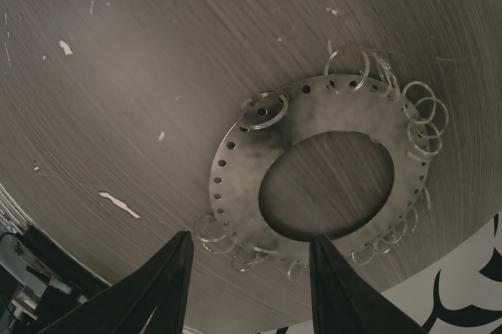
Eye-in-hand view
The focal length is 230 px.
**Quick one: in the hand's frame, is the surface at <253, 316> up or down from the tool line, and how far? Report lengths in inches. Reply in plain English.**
For the arm to point straight at the surface at <253, 316>, its up/down shift in the gripper's frame is 8.5 in down.

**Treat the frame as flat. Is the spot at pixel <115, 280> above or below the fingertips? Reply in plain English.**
The spot at pixel <115, 280> appears below the fingertips in the frame.

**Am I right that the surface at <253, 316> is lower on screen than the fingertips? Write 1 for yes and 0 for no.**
1.

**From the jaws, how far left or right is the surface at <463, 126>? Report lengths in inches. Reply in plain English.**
The lateral move that lines the hand up with the surface at <463, 126> is 5.8 in to the right.

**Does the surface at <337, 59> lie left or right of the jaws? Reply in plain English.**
In the photo, the surface at <337, 59> is found to the right of the gripper.

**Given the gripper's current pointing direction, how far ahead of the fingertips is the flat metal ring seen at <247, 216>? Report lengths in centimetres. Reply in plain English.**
The approach-axis offset between the TCP and the flat metal ring seen at <247, 216> is 3.4 cm.

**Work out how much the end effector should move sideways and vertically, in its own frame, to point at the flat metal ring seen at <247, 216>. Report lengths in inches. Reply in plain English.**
In the tool frame, pointing the fingers straight at the flat metal ring seen at <247, 216> calls for a shift of 0.2 in to the left and 0.7 in down.

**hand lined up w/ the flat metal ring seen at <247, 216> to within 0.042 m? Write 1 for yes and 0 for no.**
1

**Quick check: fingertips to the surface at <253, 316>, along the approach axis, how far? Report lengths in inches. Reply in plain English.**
The remaining forward travel before the fingers are even with the surface at <253, 316> is 1.5 in.

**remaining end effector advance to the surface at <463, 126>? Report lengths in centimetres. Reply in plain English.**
In the pointing direction, the distance still to close between the jaws and the surface at <463, 126> is 4.8 cm.

